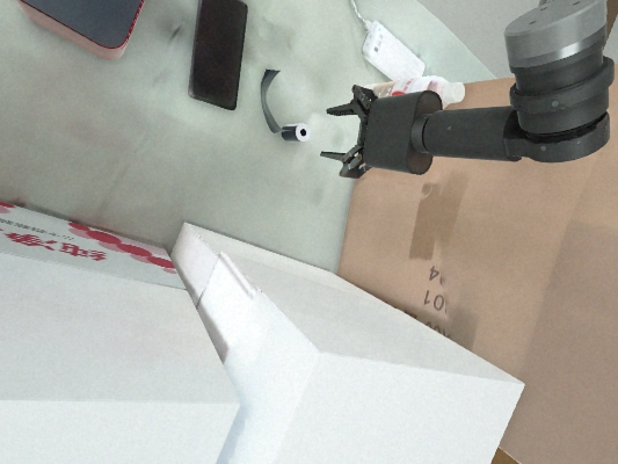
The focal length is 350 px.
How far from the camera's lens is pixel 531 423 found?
431 millimetres

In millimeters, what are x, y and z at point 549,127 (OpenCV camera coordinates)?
(174, -76, 245)

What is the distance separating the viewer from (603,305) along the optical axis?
0.372m

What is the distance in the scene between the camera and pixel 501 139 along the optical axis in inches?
11.33

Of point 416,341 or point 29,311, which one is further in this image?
point 416,341

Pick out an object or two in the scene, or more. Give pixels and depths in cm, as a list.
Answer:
- printed water carton (135, 261): 47.3 cm
- white rectangular slab (389, 64): 71.9 cm
- black smartphone (213, 71): 56.1 cm
- paper roll (299, 132): 61.4 cm

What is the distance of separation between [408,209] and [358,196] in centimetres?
14.8

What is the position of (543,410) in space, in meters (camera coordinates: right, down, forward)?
(0.290, 0.220, 0.419)

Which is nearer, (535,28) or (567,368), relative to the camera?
(535,28)

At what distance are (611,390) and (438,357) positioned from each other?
0.194 meters

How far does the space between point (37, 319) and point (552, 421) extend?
1.776ft

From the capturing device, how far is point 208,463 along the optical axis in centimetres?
25.5

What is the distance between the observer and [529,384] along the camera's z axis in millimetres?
434

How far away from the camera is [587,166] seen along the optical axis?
0.411m

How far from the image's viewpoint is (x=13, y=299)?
269 mm

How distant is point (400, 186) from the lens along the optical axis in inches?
25.53

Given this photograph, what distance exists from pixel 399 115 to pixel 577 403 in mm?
388
